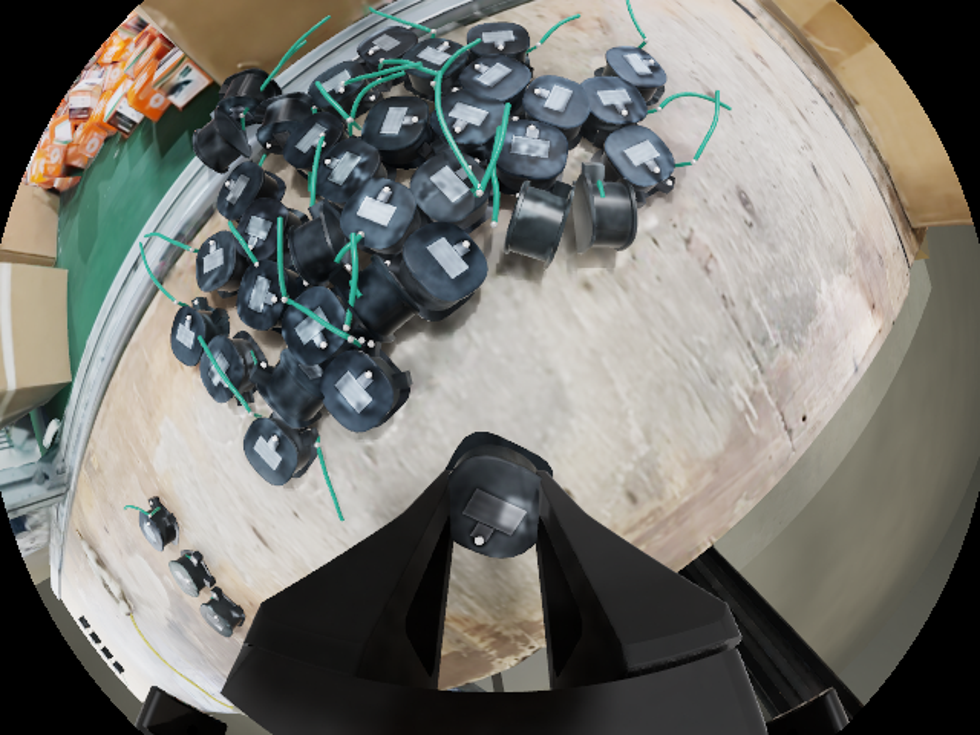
How far back from the lens is the black component at 484,492? Tell me briefly.
Roughly 96 mm.
How wide is the black component at 484,492, so I know how far to open the claw? Tell me briefly.
27 mm
